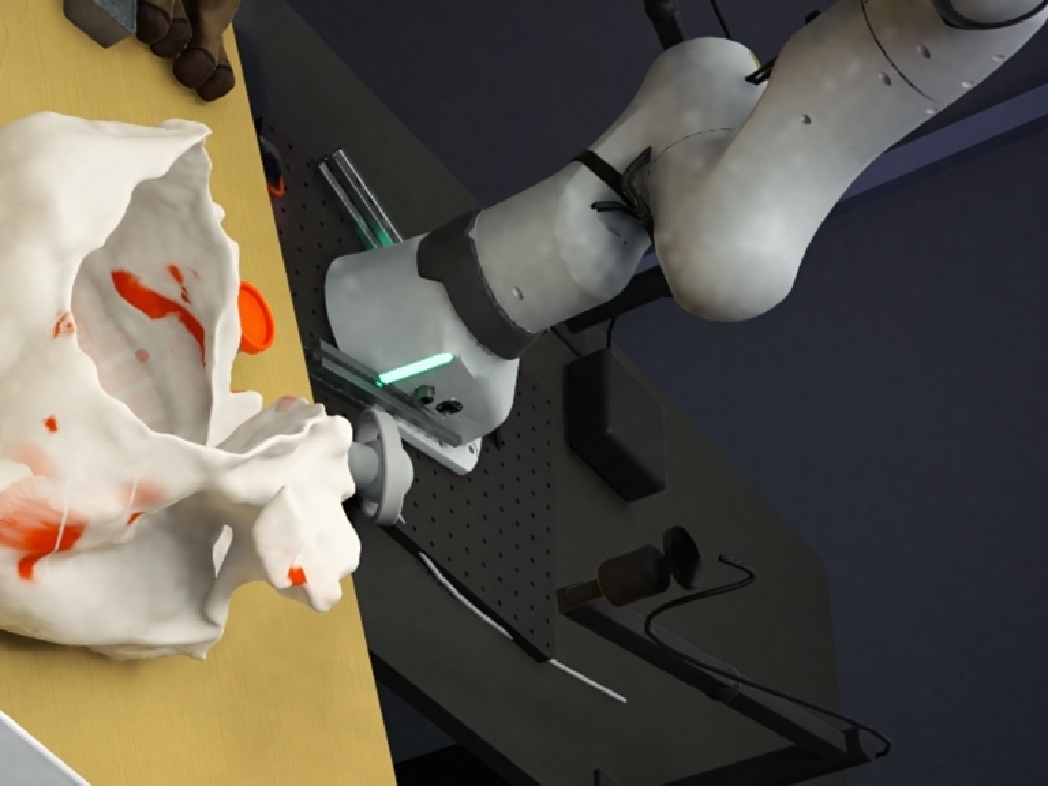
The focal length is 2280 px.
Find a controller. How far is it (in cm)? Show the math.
Position in the image: (378, 494)
Opposite edges: (364, 410), (395, 521)
Size in pixels = √((395 - 364)² + (521 - 410)²) = 115 px
Physical size ≈ 9.2 cm
Distance = focal length × physical size / size in pixels = 2280 × 9.2 / 115 = 182.4 cm
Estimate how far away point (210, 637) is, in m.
1.37
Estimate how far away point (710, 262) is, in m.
1.70
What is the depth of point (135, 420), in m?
1.22
